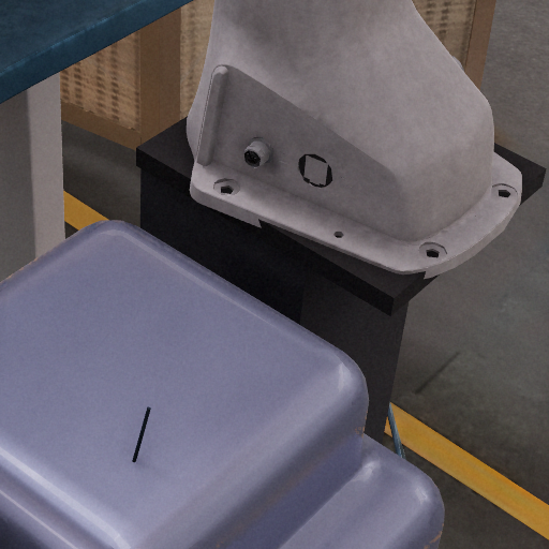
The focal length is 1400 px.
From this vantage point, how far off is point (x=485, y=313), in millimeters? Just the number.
1927

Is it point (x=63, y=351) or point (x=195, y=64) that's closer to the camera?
point (x=63, y=351)

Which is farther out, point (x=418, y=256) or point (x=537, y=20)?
point (x=537, y=20)

